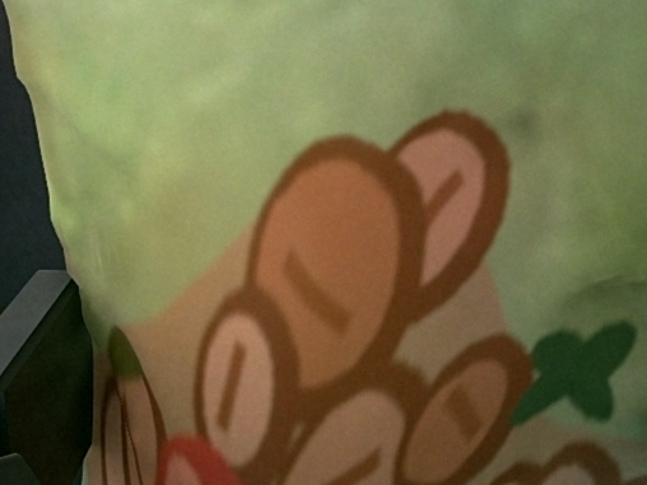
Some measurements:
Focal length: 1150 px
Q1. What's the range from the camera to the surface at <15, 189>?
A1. approximately 25.1 centimetres

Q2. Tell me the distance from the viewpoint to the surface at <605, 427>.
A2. approximately 13.8 centimetres

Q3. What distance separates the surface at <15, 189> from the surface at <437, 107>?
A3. approximately 14.6 centimetres

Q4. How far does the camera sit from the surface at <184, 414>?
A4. approximately 12.8 centimetres

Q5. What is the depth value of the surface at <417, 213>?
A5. approximately 12.9 centimetres

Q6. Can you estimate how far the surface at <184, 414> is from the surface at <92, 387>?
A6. approximately 2.7 centimetres

